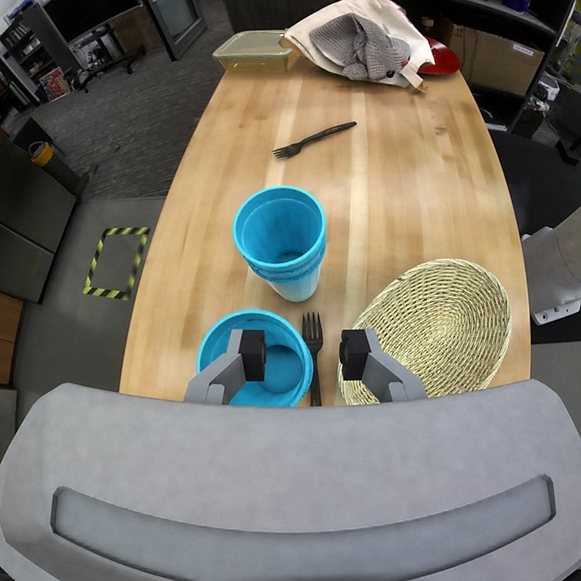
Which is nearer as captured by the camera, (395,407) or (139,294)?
(395,407)

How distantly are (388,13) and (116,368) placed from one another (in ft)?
6.234

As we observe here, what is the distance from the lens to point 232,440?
0.068 meters

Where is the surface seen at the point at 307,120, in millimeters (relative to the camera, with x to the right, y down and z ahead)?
(32, -311, 454)

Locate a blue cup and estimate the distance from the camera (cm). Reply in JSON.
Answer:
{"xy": [288, 219], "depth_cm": 27.6}

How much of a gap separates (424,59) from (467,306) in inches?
20.88

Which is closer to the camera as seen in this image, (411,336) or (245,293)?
(411,336)

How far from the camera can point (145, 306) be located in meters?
0.386

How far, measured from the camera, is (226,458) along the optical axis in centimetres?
6.4

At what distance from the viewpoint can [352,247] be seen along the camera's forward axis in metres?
0.373

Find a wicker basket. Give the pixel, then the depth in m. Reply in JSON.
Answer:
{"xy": [381, 300], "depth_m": 0.292}

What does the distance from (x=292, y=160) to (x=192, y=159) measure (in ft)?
0.609

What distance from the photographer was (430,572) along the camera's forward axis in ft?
0.118

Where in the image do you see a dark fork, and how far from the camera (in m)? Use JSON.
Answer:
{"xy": [295, 151], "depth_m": 0.431}

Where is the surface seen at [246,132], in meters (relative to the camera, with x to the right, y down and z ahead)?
(-0.081, -0.291, 0.462)

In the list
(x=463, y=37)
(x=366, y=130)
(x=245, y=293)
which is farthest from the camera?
(x=463, y=37)

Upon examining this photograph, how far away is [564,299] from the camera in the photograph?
1.046 ft

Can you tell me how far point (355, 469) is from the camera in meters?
0.061

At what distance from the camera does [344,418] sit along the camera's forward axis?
2.94 inches

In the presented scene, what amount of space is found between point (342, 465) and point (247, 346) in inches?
2.50
